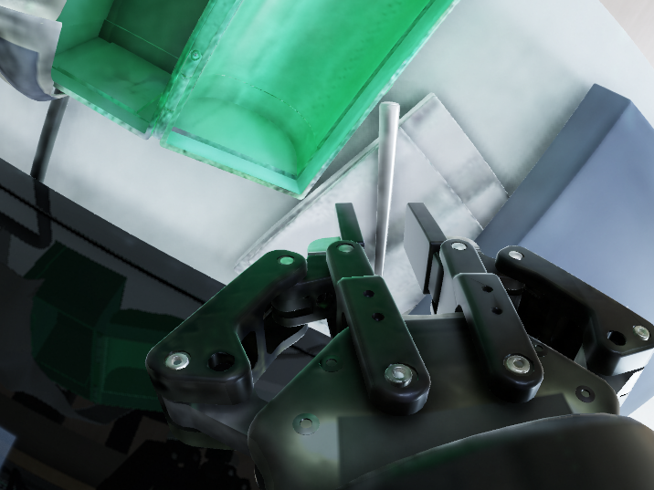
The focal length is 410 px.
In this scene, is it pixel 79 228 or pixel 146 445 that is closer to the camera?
pixel 146 445

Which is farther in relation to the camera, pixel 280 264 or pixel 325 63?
pixel 325 63

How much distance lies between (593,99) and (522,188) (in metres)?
0.064

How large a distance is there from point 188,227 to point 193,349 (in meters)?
0.189

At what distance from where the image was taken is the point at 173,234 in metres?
0.264

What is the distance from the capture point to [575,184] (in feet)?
0.572

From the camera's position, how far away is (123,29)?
18.3cm

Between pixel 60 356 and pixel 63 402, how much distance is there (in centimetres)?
2.2

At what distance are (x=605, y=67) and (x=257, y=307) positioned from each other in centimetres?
22.1

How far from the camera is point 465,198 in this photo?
22.2 centimetres

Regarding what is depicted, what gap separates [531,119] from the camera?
20.0 centimetres

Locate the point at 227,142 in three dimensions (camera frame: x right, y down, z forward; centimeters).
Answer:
(-4.6, -4.8, 18.4)

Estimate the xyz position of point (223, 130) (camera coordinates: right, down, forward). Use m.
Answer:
(-0.049, -0.055, 0.184)

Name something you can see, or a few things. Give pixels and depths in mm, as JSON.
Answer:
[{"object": "metal utensil", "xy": [383, 196], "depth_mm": 214}]

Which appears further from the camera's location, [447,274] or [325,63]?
[325,63]

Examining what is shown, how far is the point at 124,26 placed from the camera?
18.1cm

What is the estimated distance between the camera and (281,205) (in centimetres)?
24.5

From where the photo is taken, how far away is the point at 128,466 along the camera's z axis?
0.136 m
